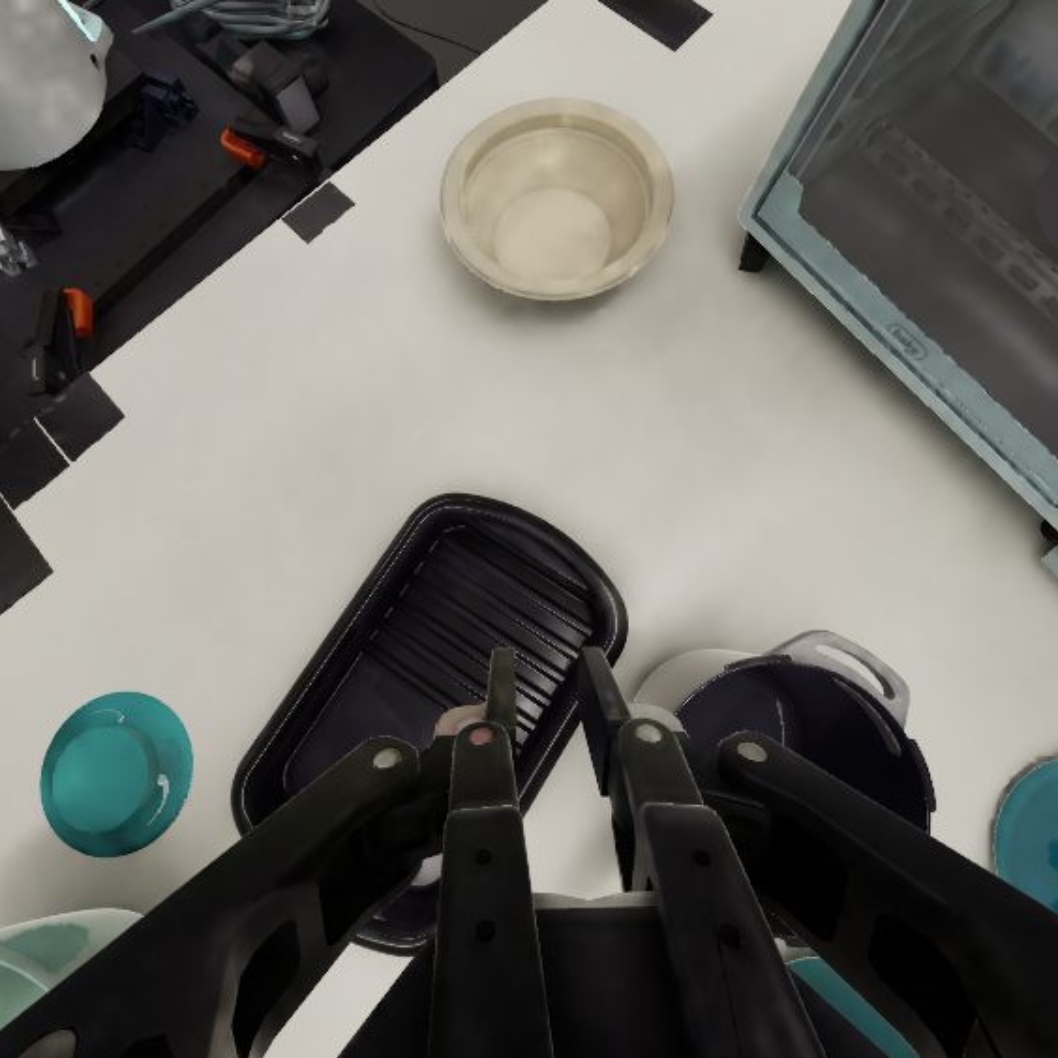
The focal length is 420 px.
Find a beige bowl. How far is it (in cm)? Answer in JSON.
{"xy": [556, 188], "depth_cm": 32.7}
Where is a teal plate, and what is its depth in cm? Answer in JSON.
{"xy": [111, 794], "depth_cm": 26.2}
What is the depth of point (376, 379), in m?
0.310
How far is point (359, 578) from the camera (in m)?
0.288
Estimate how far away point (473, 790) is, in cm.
7.4
